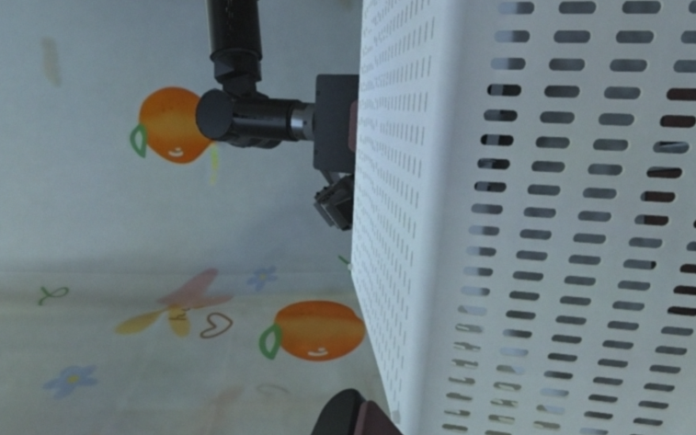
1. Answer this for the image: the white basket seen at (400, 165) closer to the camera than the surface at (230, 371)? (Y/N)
Y.
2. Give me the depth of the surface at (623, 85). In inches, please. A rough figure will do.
5 in.
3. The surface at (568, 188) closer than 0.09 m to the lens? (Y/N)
N.
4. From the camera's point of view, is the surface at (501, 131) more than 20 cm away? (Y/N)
N.
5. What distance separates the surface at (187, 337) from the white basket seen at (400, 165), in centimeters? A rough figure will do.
59 cm.
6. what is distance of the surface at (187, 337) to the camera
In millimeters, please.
632 mm.
